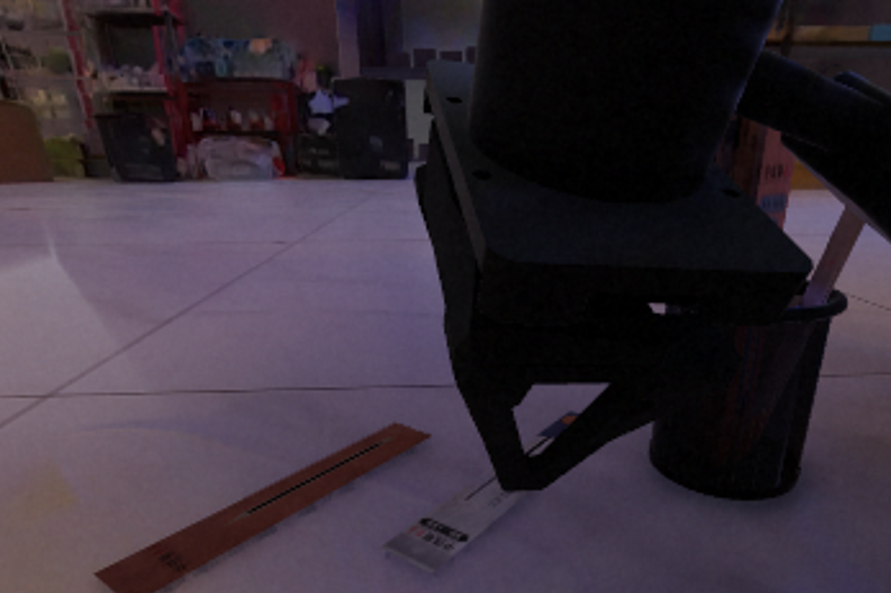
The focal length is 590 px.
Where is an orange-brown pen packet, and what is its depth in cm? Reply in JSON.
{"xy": [270, 509], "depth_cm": 29.8}
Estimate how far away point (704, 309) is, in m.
0.117
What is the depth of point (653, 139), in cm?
11.1
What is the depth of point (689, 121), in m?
0.110
